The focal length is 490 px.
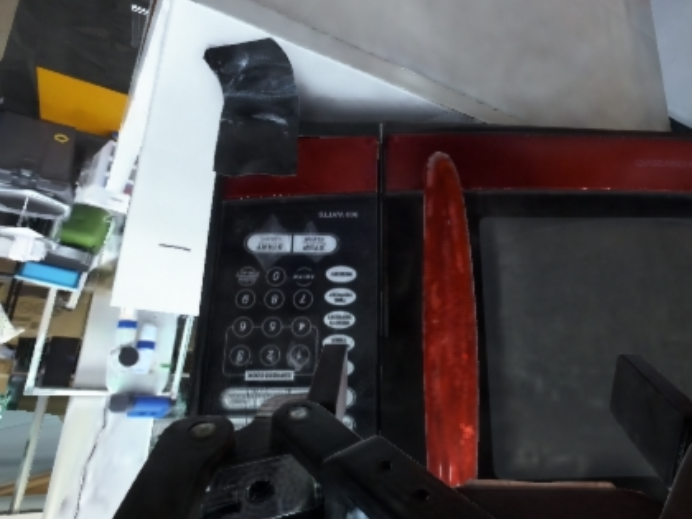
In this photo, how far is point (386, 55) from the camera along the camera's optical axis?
0.311 metres

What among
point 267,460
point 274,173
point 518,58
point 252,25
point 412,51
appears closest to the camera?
point 267,460

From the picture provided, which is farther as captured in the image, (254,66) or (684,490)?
(254,66)

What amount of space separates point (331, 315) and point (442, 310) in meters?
0.074

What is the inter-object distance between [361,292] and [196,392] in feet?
0.327

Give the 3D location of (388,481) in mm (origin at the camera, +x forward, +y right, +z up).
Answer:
(79, 7, -36)

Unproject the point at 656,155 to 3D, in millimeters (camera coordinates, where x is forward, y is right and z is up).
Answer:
(283, 196, 66)

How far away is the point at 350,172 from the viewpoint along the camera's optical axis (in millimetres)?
296

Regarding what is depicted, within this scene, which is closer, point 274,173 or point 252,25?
point 252,25

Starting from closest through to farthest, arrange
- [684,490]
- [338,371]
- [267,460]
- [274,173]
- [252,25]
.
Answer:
[684,490] < [267,460] < [338,371] < [252,25] < [274,173]

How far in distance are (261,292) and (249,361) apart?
38 mm

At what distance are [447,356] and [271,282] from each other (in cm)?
11.5

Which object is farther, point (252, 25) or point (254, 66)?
point (254, 66)

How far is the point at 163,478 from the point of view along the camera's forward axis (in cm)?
9.0

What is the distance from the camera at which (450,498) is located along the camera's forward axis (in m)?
0.075

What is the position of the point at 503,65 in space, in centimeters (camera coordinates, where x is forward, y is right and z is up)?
(36.2, 12.2, 15.0)

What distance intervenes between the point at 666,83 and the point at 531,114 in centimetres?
60.0

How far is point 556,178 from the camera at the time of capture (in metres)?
0.284

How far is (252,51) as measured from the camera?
0.289 meters

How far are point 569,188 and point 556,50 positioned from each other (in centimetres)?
18.7

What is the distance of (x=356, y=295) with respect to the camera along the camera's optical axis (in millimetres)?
278

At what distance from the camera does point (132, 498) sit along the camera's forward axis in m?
0.085

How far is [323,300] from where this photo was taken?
279mm
